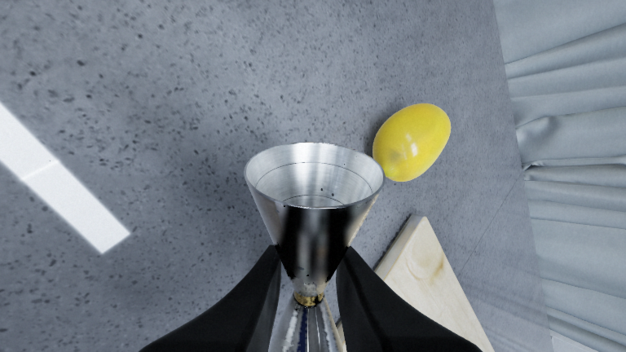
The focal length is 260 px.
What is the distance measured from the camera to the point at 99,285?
14.7 cm

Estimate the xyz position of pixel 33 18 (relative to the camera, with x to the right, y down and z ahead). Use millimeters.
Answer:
(-134, -75, 125)

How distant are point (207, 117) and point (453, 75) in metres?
0.31

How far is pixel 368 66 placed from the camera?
250 millimetres

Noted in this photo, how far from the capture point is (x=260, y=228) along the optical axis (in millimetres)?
200

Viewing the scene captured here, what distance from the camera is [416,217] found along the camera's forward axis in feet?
0.96

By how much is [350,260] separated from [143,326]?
0.15 metres

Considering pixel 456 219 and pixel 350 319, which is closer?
pixel 350 319

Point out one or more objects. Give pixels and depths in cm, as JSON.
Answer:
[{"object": "yellow lemon", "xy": [411, 143], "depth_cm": 21.0}, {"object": "silver double jigger", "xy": [301, 222], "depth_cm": 7.3}]

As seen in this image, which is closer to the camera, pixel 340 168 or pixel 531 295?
pixel 340 168

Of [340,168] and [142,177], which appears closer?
[340,168]

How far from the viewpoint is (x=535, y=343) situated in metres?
0.63

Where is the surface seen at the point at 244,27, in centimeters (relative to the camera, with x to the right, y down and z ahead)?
(-4.7, -10.4, 18.1)

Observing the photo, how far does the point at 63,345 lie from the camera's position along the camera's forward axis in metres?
0.14

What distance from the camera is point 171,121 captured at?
0.527 feet

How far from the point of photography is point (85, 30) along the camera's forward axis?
135mm

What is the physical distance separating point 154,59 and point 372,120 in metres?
0.19
